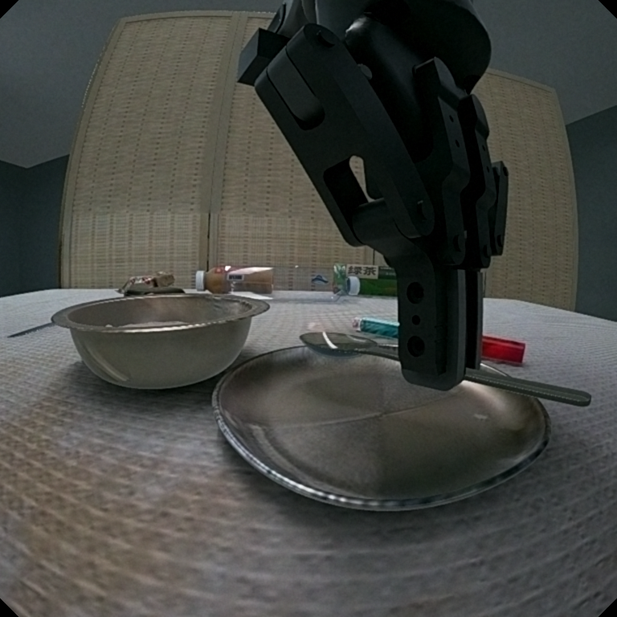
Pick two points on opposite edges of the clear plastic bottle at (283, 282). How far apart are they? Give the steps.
Actual span ≈ 21.3 cm
Opposite edges: (221, 282), (350, 284)
Span in pixels = √((350 − 221)² + (284 − 282)²) = 129 px
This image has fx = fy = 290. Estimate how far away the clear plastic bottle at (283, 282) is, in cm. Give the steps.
Distance = focal length × actual span ÷ span in pixels = 290 × 21.3 ÷ 129 = 47.9 cm
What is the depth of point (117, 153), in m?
0.634
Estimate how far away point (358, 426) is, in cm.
10.8
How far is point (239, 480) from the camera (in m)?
0.075
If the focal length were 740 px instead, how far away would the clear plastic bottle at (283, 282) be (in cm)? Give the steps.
Distance = focal length × actual span ÷ span in pixels = 740 × 21.3 ÷ 129 = 122.2 cm
